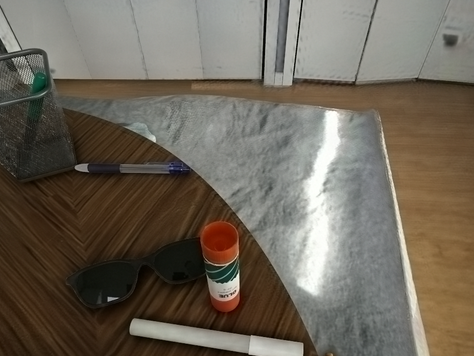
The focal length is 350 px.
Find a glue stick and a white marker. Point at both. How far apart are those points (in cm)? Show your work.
Glue stick: at (227, 288), depth ~ 28.0 cm
White marker: at (219, 337), depth ~ 29.3 cm
Offset in the image plane ~ 4.3 cm
Depth offset = 29.3 - 28.0 = 1.3 cm
Distance = sqrt(offset in the image plane**2 + depth offset**2) = sqrt(4.3**2 + 1.3**2) = 4.5 cm
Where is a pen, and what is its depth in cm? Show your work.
Pixel: (179, 169)
Edge pixels: (75, 166), (191, 168)
Apparent size = sqrt((191 - 75)**2 + (168 - 166)**2) = 116 px
Physical size ~ 14.0 cm
Distance from the camera = focal length * physical size / apparent size = 350 * 14.0 / 116 = 42.2 cm
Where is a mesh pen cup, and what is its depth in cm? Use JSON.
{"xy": [44, 171], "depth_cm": 41.9}
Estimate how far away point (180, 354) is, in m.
0.301
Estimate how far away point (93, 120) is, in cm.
49.0
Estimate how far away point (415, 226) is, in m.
1.547
